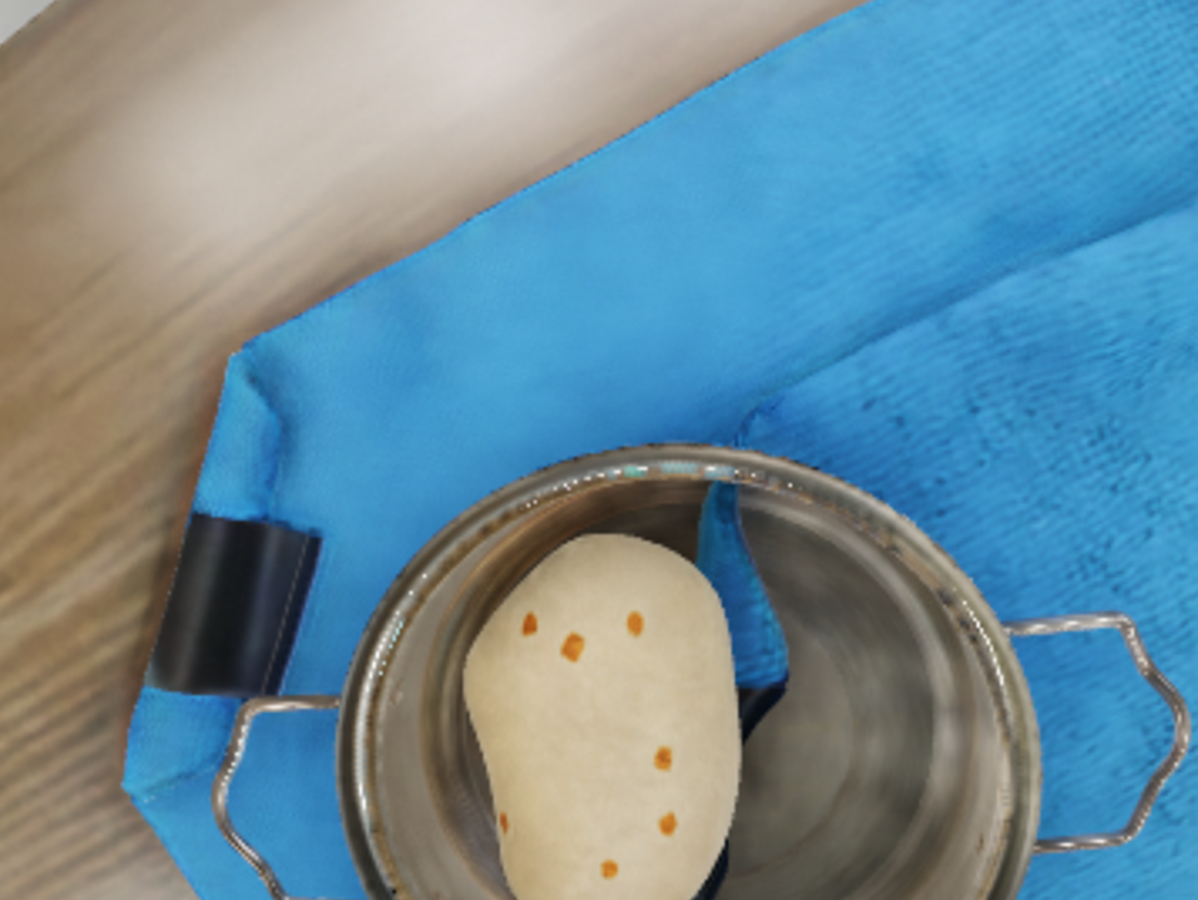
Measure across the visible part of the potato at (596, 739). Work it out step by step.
Actual span ≈ 3.7 cm
Opposite edges: (486, 765), (738, 708)
Apparent span = sqrt((738 - 486)^2 + (765 - 708)^2) = 258 px
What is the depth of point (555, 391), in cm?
19.8
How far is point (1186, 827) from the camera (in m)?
0.19
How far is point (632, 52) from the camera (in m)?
0.20
